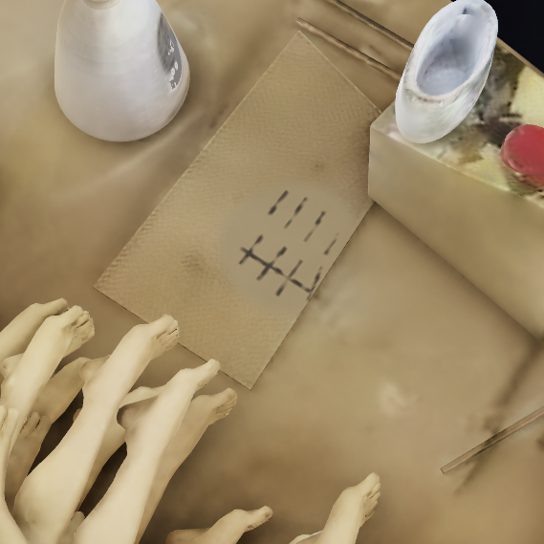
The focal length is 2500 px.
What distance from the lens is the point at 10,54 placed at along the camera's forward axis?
102.9cm

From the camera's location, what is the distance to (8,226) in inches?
39.34

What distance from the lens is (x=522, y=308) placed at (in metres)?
0.96

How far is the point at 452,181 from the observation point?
2.994 feet

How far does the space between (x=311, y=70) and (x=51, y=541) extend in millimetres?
251

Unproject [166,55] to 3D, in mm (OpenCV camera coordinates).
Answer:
(-41, -85, 981)

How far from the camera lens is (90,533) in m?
0.86

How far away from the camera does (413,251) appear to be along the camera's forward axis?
0.99 meters

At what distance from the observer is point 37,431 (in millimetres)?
939

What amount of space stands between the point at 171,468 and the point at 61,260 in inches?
4.28

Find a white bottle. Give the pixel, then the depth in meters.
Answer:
[132,77], 0.971 meters

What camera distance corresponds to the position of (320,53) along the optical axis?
102.0cm

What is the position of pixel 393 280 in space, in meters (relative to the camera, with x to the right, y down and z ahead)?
(0.048, 0.003, 0.983)
